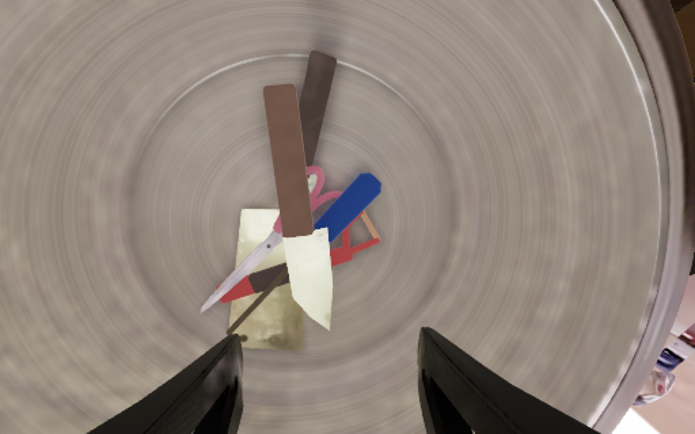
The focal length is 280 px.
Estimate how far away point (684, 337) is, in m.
0.458
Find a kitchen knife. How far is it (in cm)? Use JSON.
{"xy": [287, 129], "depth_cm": 24.3}
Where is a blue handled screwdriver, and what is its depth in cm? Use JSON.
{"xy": [341, 209], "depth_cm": 27.1}
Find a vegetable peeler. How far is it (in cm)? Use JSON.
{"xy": [242, 286], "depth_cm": 29.1}
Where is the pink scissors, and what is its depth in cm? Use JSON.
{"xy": [242, 267], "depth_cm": 28.2}
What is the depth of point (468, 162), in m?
0.289
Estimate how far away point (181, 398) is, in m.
0.057
